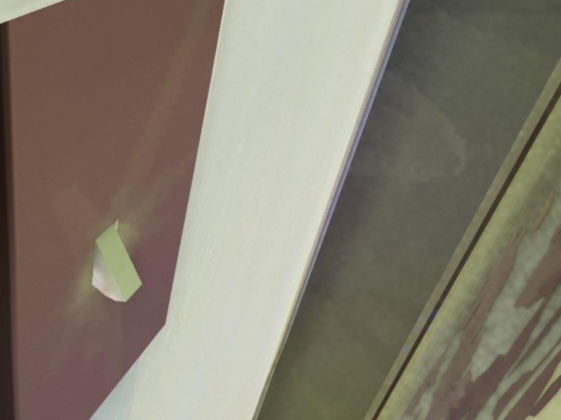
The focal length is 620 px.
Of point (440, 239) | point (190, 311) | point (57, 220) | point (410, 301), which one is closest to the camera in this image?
point (57, 220)

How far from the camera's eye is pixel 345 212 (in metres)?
0.528

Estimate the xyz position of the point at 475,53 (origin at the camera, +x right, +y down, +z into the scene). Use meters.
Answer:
(0.133, -0.106, 0.419)

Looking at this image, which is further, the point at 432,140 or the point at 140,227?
the point at 432,140

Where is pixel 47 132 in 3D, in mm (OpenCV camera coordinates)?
(-36, -12, 94)

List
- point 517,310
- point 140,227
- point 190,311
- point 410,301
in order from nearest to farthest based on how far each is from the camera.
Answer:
point 140,227 < point 190,311 < point 517,310 < point 410,301

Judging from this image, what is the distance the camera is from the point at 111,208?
0.126 m

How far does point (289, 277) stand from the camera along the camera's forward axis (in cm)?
46.3

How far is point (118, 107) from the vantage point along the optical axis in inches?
4.38

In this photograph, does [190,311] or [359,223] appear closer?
[190,311]

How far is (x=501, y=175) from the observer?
43.1 centimetres

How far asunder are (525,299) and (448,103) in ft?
0.745

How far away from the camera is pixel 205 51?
0.138 metres

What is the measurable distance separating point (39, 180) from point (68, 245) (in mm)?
22

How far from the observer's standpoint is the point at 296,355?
2.117 ft

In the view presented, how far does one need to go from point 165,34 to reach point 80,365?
8.1 centimetres

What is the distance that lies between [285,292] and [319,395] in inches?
9.27

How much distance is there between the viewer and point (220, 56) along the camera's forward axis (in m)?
0.148

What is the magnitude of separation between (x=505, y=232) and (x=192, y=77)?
0.263 metres

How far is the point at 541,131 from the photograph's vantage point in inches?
14.78

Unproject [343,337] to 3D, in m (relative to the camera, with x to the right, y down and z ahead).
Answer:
(0.062, 0.124, 0.606)

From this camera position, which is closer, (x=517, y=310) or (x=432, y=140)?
(x=517, y=310)

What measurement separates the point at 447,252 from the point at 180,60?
1.376ft
